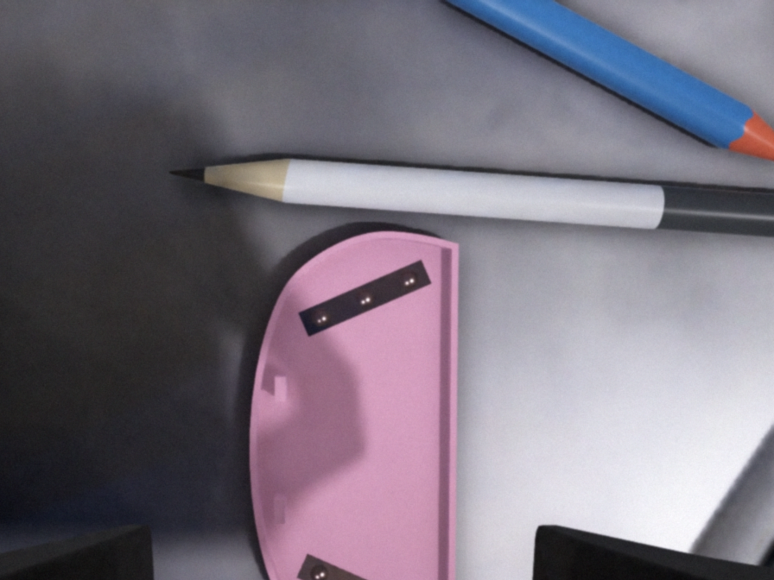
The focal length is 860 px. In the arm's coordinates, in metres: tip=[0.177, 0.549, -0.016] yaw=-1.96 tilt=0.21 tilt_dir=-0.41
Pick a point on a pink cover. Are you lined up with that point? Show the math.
Pink cover: at (390, 417)
Spot straight below the gripper: (339, 504)
Offset right in the image ≈ 0.009 m
Offset up in the image ≈ 0.015 m
Image right, in the arm's axes = (cos(yaw), sin(yaw)) = (cos(-1.96), sin(-1.96)) = (-0.379, -0.925)
Image up, in the arm's axes = (-sin(yaw), cos(yaw)) = (0.925, -0.379)
Move = offset right · image right + offset up · image up = 0.009 · (-0.379, -0.925) + 0.015 · (0.925, -0.379) = (0.010, -0.014) m
New position = tip + move = (0.177, 0.549) + (0.010, -0.014) = (0.187, 0.535) m
Length of the move = √(0.010² + (-0.014)²) = 0.017 m
Lined up (within 0.02 m)? 0.017 < 0.02, so yes
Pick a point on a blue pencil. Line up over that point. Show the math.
Blue pencil: at (517, 21)
Spot straight below the gripper: (339, 504)
Offset right in the image ≈ 0.029 m
Offset up in the image ≈ 0.080 m
Image right, in the arm's axes = (cos(yaw), sin(yaw)) = (cos(-1.96), sin(-1.96)) = (-0.379, -0.925)
Image up, in the arm's axes = (-sin(yaw), cos(yaw)) = (0.925, -0.379)
Move = offset right · image right + offset up · image up = 0.029 · (-0.379, -0.925) + 0.080 · (0.925, -0.379) = (0.063, -0.057) m
New position = tip + move = (0.177, 0.549) + (0.063, -0.057) = (0.240, 0.492) m
Length of the move = √(0.063² + (-0.057)²) = 0.085 m
Lined up before moving (within 0.02 m)? 0.085 ≥ 0.02, so no
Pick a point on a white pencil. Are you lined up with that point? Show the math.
White pencil: at (670, 202)
Spot straight below the gripper: (339, 504)
Offset right in the image ≈ 0.054 m
Offset up in the image ≈ 0.050 m
Image right, in the arm's axes = (cos(yaw), sin(yaw)) = (cos(-1.96), sin(-1.96)) = (-0.379, -0.925)
Image up, in the arm's axes = (-sin(yaw), cos(yaw)) = (0.925, -0.379)
Move = offset right · image right + offset up · image up = 0.054 · (-0.379, -0.925) + 0.050 · (0.925, -0.379) = (0.026, -0.069) m
New position = tip + move = (0.177, 0.549) + (0.026, -0.069) = (0.203, 0.480) m
Length of the move = √(0.026² + (-0.069)²) = 0.074 m
Lined up (within 0.02 m)? 0.074 ≥ 0.02, so no
